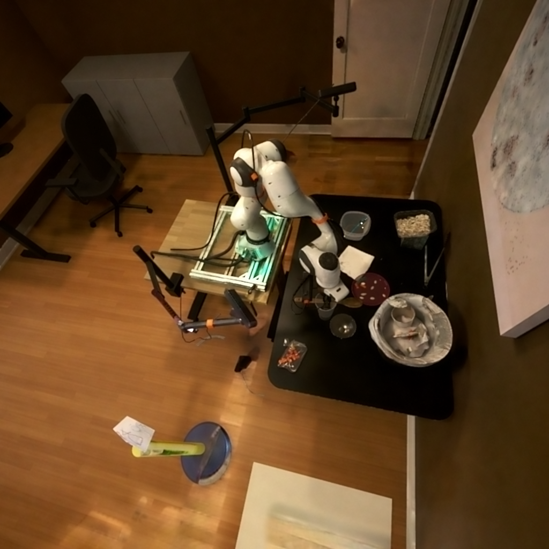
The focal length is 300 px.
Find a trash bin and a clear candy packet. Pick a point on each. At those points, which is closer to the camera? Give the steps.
Trash bin: pixel (436, 328), depth ≈ 120.6 cm
Clear candy packet: pixel (288, 358), depth ≈ 141.5 cm
Compare the depths: 120.6 < 141.5
Closer: trash bin
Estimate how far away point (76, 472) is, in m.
1.96
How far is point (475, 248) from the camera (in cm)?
123.9
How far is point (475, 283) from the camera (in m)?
1.19
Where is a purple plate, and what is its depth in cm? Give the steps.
Pixel: (380, 287)
Edge pixels: (351, 289), (389, 289)
Apparent size = 389 − 351 = 38 px
True size ≈ 18.8 cm
Depth = focal length × true size ÷ apparent size = 300 × 18.8 ÷ 38 = 148.4 cm
